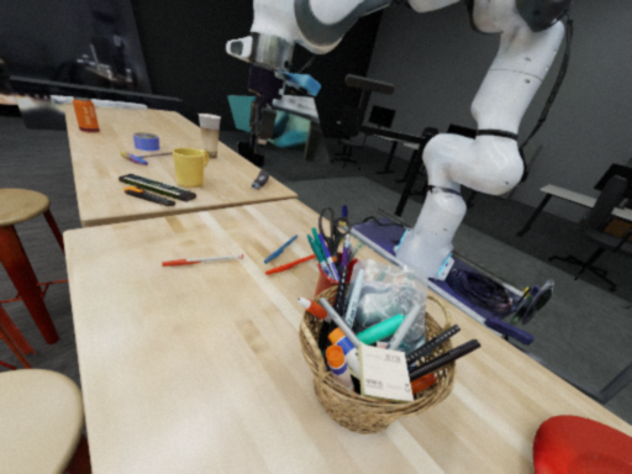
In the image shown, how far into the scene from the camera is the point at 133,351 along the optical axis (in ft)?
1.10

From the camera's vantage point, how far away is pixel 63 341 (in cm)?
127.9

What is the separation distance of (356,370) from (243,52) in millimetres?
590

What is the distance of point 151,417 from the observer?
0.913 ft

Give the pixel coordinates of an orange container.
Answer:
(85,114)

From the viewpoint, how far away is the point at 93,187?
2.232ft

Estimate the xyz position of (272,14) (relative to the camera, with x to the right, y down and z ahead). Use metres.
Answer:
(-0.079, -0.404, 0.459)

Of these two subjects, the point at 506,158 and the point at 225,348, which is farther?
the point at 506,158

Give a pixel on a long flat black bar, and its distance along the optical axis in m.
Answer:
(136, 180), 0.721 m

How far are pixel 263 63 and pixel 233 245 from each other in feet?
1.24

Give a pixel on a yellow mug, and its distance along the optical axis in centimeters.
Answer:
[187,175], 76.8 centimeters

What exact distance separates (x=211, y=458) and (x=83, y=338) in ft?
0.77

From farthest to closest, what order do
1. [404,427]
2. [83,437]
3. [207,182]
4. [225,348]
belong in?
[207,182]
[83,437]
[225,348]
[404,427]

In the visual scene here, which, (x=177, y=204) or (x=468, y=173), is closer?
(x=468, y=173)

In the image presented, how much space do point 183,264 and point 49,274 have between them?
1.83 m

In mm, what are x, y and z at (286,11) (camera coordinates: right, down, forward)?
(-53, -411, 461)

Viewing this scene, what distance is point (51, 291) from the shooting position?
1.50 metres

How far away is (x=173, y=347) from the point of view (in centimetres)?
35.0

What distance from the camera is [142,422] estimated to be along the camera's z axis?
10.75 inches

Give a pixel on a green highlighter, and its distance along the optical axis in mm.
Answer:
[380, 331], 303 mm

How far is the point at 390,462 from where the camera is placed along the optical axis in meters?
0.29
